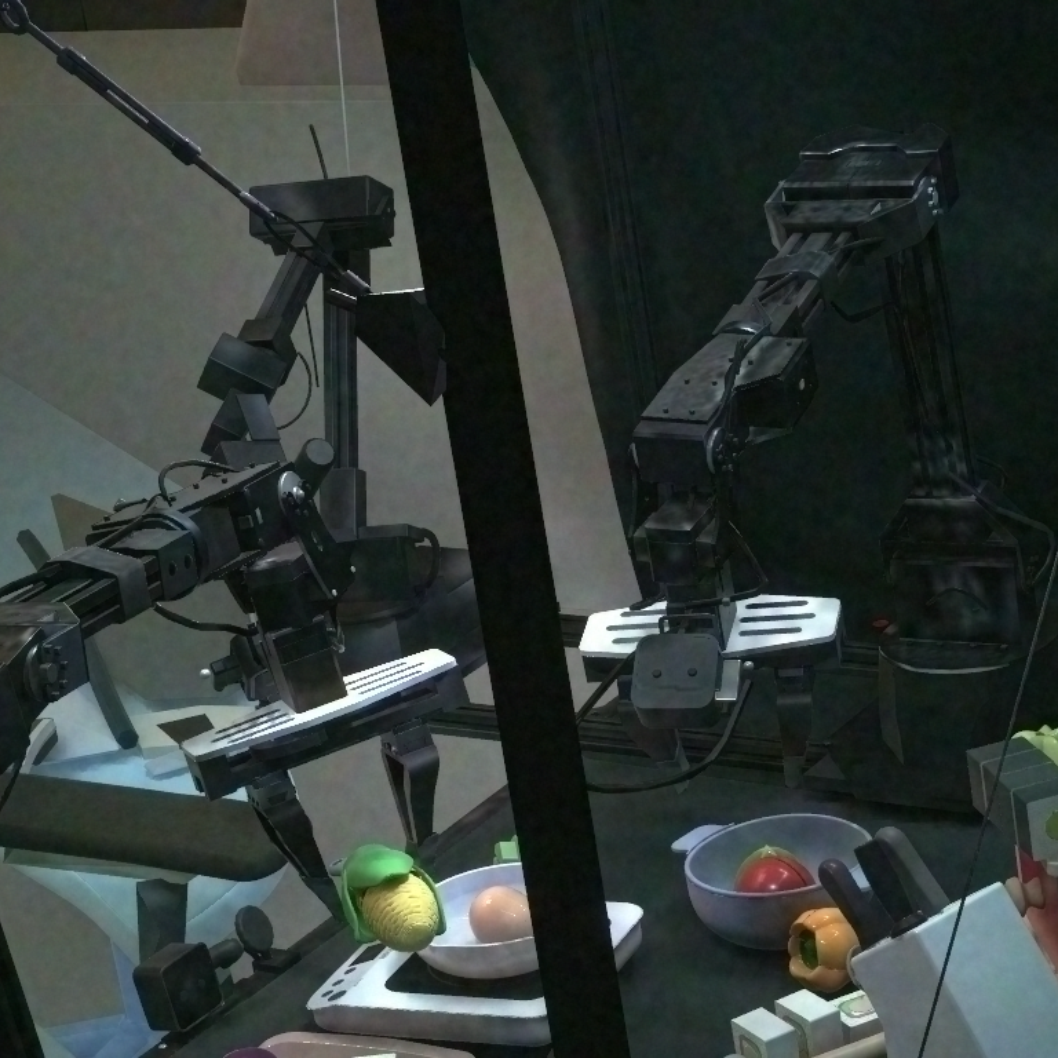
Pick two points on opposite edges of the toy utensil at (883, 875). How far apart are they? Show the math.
Actual size ≈ 5.3 cm
Opposite edges: (866, 841), (910, 930)
Size in the image = √((910 − 866)² + (930 − 841)²) = 99 px
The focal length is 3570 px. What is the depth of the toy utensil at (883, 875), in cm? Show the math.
Distance = focal length × actual size ÷ size in the image = 3570 × 5.3 ÷ 99 = 191.1 cm
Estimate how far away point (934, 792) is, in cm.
236.6
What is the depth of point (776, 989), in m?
2.185
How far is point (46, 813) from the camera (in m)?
2.832
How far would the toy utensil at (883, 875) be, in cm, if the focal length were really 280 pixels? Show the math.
Distance = focal length × actual size ÷ size in the image = 280 × 5.3 ÷ 99 = 15.0 cm
